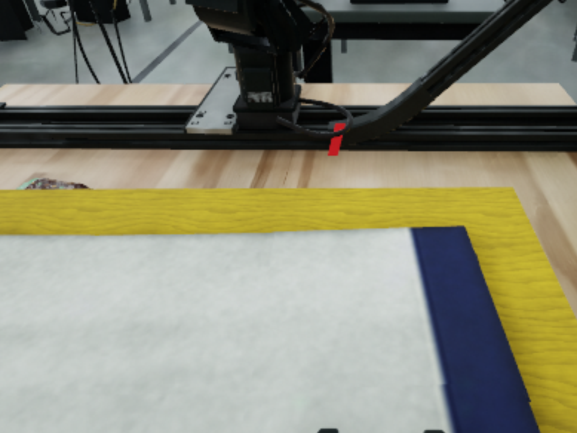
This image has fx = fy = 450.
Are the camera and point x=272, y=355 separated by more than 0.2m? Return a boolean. false
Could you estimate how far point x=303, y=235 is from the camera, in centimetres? approx. 18.7cm
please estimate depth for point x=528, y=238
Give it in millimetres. approx. 183mm
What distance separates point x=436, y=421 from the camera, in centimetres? approx. 11.8cm
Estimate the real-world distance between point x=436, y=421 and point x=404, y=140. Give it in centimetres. approx. 36.5cm
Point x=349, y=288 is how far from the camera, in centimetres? approx. 16.0cm
